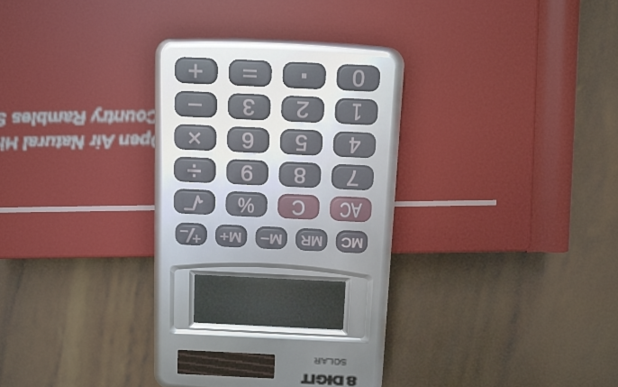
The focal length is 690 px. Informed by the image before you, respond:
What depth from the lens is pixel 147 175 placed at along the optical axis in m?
0.170

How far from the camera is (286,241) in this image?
0.165 m

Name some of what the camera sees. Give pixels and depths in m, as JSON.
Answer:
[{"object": "calculator", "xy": [287, 124], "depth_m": 0.160}]

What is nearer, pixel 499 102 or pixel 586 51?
pixel 499 102

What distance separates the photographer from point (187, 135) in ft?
0.524

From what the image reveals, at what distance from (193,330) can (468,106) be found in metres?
0.086

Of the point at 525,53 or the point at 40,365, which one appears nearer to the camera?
the point at 525,53

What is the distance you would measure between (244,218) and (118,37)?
52 millimetres

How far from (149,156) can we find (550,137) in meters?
0.097

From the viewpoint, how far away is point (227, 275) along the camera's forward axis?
0.552 ft

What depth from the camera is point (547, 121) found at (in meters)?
0.167

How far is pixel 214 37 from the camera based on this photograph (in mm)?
158

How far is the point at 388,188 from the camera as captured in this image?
163 mm

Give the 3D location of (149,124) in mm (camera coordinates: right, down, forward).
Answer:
(-39, -17, 168)

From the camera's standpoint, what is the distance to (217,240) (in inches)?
6.49

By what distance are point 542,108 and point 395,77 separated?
0.124ft

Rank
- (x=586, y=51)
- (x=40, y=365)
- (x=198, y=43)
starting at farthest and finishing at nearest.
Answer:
(x=40, y=365)
(x=586, y=51)
(x=198, y=43)

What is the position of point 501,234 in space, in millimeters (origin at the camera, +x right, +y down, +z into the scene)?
(48, 10, 172)
